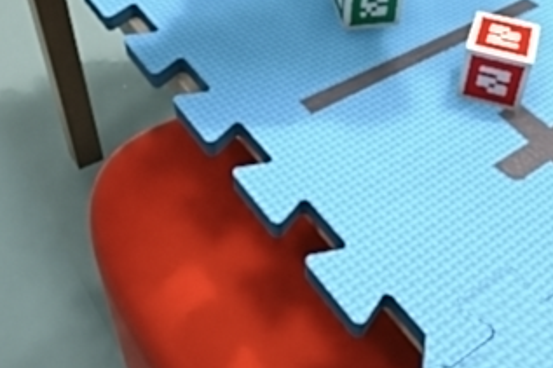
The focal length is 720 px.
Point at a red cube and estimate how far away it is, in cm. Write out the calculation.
Location: (510, 65)
Opposite edges: (487, 104), (508, 19)
Span in pixels = √((508 − 487)² + (104 − 19)²) = 88 px
True span ≈ 4.5 cm
Distance = focal length × true span / span in pixels = 720 × 4.5 / 88 = 36.8 cm
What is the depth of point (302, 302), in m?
0.357
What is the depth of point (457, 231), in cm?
30.7
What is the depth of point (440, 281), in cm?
28.7
